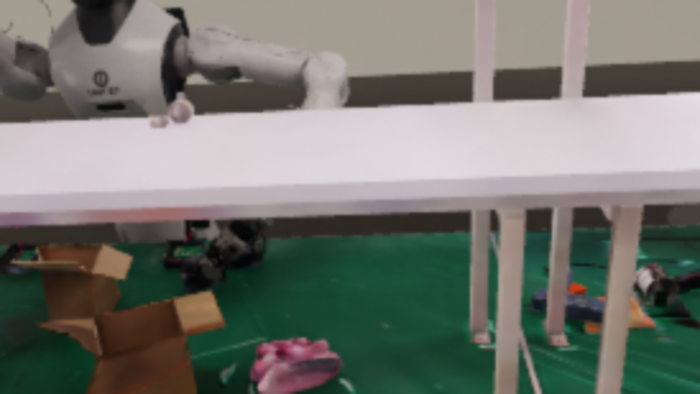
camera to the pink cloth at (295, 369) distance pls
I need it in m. Around 1.28 m.
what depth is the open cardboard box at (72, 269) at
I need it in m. Around 1.45 m.
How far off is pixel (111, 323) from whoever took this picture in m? Around 1.33 m.
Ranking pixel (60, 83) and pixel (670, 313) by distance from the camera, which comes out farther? Pixel (60, 83).
